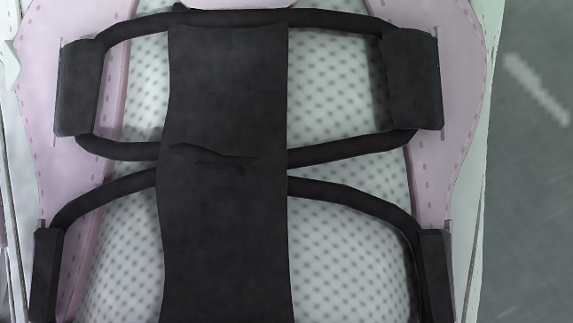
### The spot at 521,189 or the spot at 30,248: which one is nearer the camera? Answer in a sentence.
The spot at 30,248 is the nearer one.

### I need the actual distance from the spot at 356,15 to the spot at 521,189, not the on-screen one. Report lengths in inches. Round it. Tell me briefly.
~5 inches

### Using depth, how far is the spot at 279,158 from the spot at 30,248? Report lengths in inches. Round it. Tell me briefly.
Somewhere around 2 inches.

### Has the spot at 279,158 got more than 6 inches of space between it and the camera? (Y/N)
N

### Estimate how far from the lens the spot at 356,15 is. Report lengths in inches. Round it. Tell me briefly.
Roughly 4 inches from the viewpoint.

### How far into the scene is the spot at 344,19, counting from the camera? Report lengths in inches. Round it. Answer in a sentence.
It's roughly 4 inches from the lens.

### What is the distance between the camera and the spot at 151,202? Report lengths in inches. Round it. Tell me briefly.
Depth: 4 inches.

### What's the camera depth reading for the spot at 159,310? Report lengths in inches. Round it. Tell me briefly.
4 inches, roughly.

